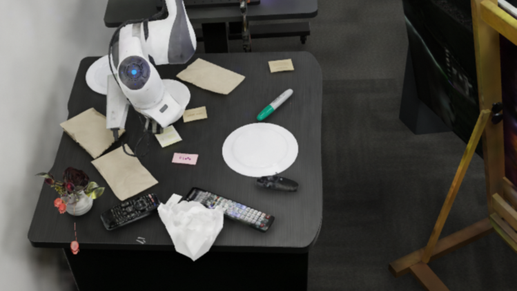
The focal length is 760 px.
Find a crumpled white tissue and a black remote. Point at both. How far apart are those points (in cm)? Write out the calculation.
Crumpled white tissue: at (198, 234), depth ≈ 170.3 cm
Black remote: at (149, 204), depth ≈ 180.9 cm
Offset across the image ≈ 13.0 cm
Depth offset = 180.9 − 170.3 = 10.6 cm
Total distance = √(offset across the image² + depth offset²) = √(13.0² + 10.6²) = 16.8 cm
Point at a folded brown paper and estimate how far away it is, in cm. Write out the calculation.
Position in the image: (88, 128)
Opposite edges: (77, 142), (104, 115)
Size in pixels = √((104 − 77)² + (142 − 115)²) = 38 px
Physical size ≈ 10.6 cm
Distance from the camera = focal length × physical size ÷ size in pixels = 760 × 10.6 ÷ 38 = 212.0 cm
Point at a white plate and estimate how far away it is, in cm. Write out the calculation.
Position in the image: (250, 159)
Opposite edges: (222, 149), (298, 149)
Size in pixels = 298 − 222 = 76 px
Physical size ≈ 18.8 cm
Distance from the camera = focal length × physical size ÷ size in pixels = 760 × 18.8 ÷ 76 = 188.0 cm
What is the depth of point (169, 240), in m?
1.755
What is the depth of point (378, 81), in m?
3.282
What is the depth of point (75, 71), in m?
2.550
